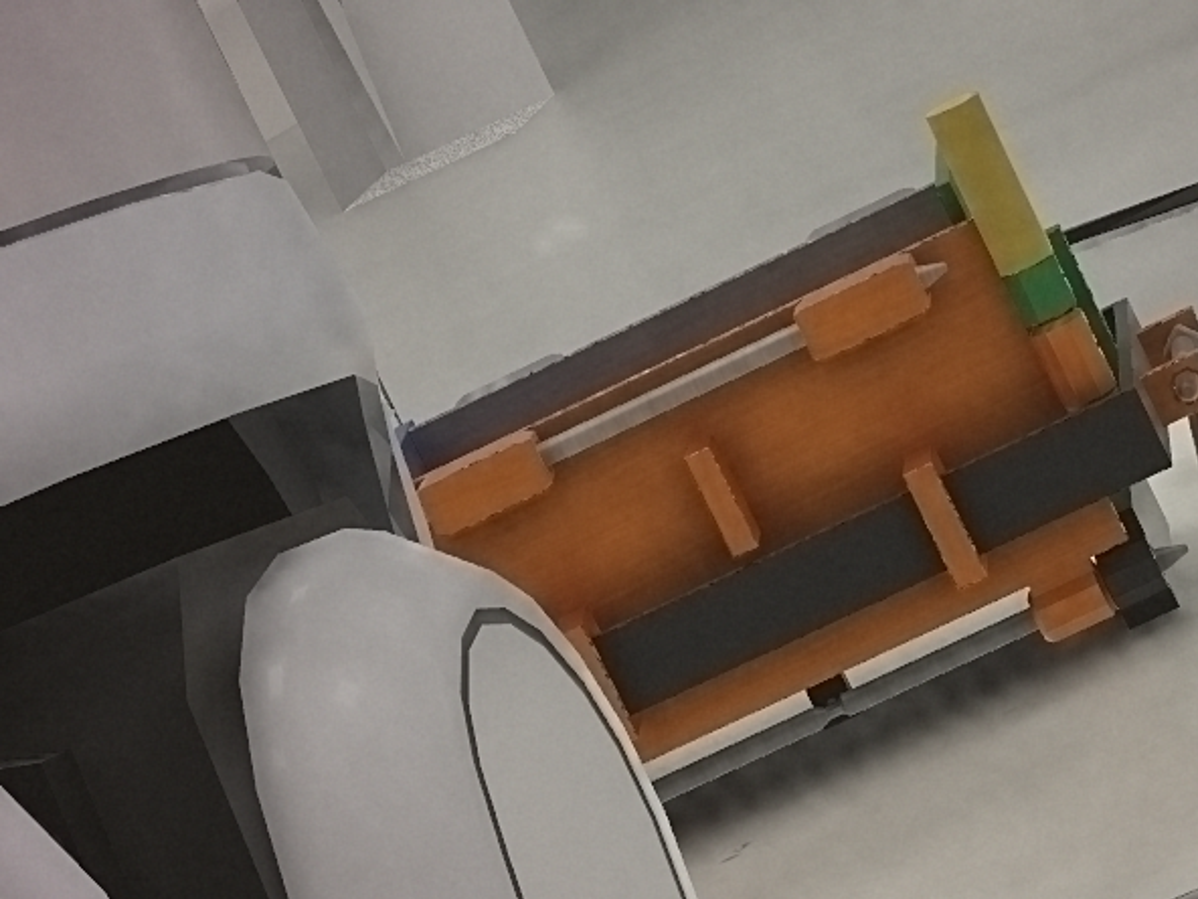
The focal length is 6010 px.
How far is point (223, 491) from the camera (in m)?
1.156
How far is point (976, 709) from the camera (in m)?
1.515
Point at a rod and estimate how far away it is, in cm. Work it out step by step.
Position in the image: (555, 448)
Edges: (540, 456), (801, 334)
Size in pixels = sqrt((801 - 540)**2 + (456 - 334)**2) = 288 px
True size ~ 7.2 cm
Distance = focal length * true size / size in pixels = 6010 * 7.2 / 288 = 150.2 cm
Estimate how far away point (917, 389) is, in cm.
149.4
